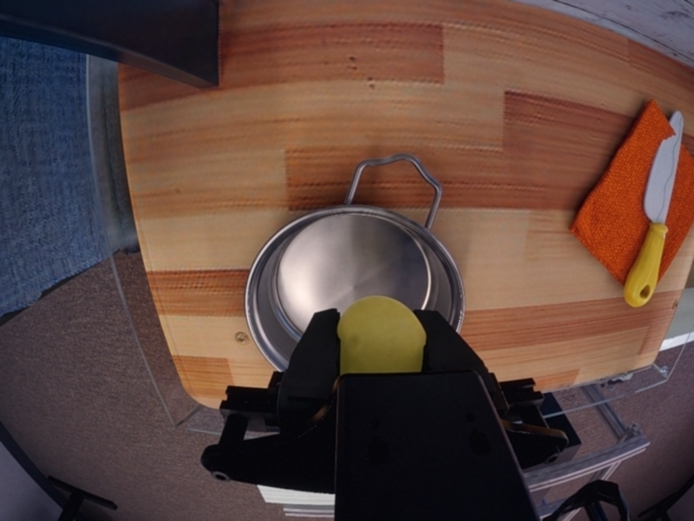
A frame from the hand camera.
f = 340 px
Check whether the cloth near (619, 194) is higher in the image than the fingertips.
Yep
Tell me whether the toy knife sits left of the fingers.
Nope
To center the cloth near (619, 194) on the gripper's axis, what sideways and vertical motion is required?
140 millimetres to the right, 57 millimetres up
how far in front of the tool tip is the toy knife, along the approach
Approx. 28 millimetres
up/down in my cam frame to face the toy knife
Up
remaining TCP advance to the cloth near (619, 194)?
Approx. 37 millimetres
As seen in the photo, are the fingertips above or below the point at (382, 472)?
Above
